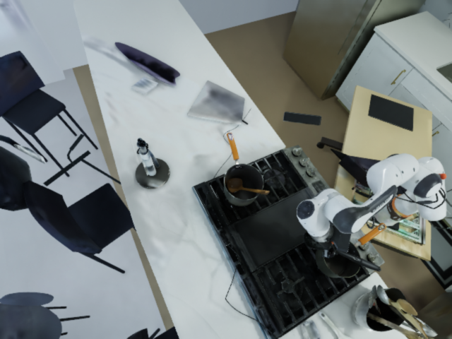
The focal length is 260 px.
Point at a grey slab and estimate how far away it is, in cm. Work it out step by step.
Pixel: (207, 108)
Endpoints: (197, 98), (243, 106)
Span in pixels = √((243 − 197)² + (106 − 98)²) = 47 px
True span ≈ 29.7 cm
Distance = focal length × true span ÷ span in pixels = 260 × 29.7 ÷ 47 = 164.3 cm
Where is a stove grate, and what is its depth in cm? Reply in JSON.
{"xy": [284, 329], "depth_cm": 105.8}
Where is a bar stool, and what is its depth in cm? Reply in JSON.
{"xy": [42, 119], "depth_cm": 177.0}
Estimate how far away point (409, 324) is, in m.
0.961
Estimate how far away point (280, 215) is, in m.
1.294
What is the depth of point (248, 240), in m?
1.222
